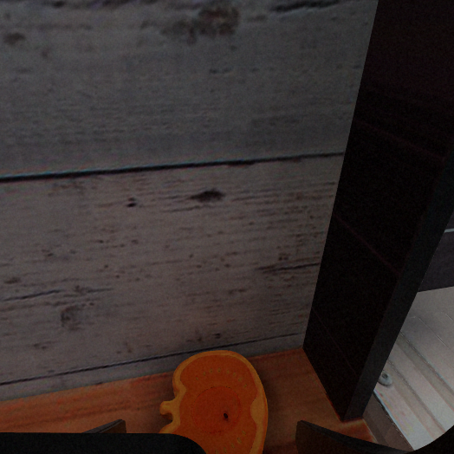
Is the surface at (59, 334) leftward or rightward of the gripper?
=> left
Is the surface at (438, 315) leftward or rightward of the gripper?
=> right
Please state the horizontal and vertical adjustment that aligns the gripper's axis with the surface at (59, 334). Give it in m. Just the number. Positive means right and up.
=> -0.071, 0.030
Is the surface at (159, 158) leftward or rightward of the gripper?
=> left
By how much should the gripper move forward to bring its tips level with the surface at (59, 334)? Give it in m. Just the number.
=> 0.025
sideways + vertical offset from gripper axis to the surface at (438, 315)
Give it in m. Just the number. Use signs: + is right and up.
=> 0.134, 0.016
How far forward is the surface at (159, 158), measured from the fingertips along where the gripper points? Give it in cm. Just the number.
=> 1.9
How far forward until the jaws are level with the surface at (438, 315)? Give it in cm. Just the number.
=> 6.3
